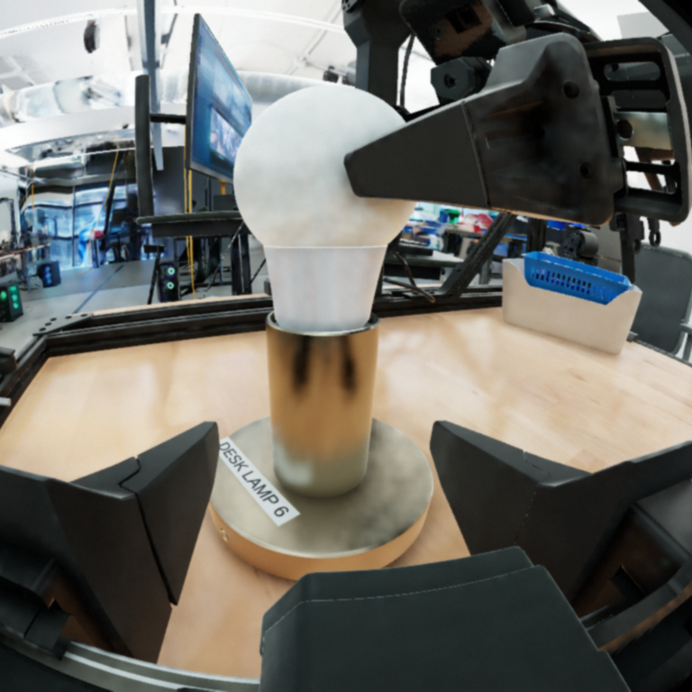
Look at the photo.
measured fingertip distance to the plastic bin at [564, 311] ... 38.9 cm
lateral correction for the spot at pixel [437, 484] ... 5.7 cm to the right
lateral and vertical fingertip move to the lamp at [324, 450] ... 0.0 cm to the left, 0.8 cm down
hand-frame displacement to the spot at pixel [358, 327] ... 1.0 cm to the right, 3.4 cm up, 1.2 cm forward
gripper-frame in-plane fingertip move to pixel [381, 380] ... 5.3 cm to the right, 3.4 cm down
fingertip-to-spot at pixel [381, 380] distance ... 16.0 cm
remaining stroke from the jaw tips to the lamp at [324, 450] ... 0.7 cm
